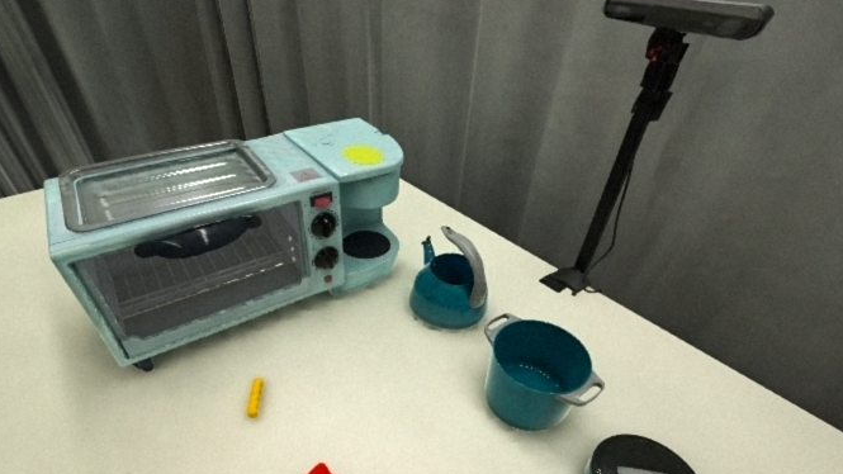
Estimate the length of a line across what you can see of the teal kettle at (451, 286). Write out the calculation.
Real size ≈ 13.9 cm
Endpoints: (441, 328), (464, 235)
Apparent size = sqrt((464 - 441)^2 + (328 - 235)^2) = 96 px
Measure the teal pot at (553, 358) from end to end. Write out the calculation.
Real size ≈ 13.0 cm
Endpoints: (544, 322), (544, 429)
Apparent size = 429 - 322 = 107 px
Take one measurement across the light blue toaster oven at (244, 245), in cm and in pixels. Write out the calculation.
Real size ≈ 47.3 cm
Endpoints: (65, 282), (382, 217)
Apparent size = sqrt((382 - 65)^2 + (282 - 217)^2) = 324 px
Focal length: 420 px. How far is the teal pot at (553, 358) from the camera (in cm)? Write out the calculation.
Depth = focal length * real size / apparent size = 420 * 13.0 / 107 = 51.0 cm
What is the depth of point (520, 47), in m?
0.84
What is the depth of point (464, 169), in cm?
108.9
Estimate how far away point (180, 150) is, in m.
0.58
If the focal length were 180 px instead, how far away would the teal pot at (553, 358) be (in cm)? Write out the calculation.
Depth = focal length * real size / apparent size = 180 * 13.0 / 107 = 21.9 cm
